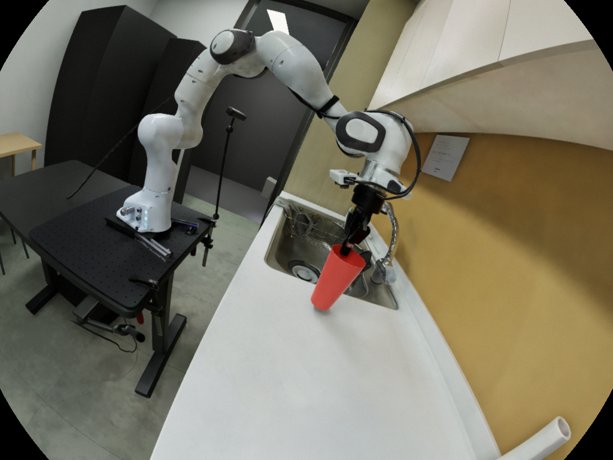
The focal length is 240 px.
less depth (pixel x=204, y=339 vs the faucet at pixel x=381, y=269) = pixel x=204, y=339
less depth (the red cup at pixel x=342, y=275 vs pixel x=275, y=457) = pixel x=275, y=457
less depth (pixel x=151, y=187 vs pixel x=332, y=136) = pixel x=151, y=187
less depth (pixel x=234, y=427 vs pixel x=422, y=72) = pixel x=234, y=427
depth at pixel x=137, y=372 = 82.8 cm
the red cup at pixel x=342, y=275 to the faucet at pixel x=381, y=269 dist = 40.9 cm
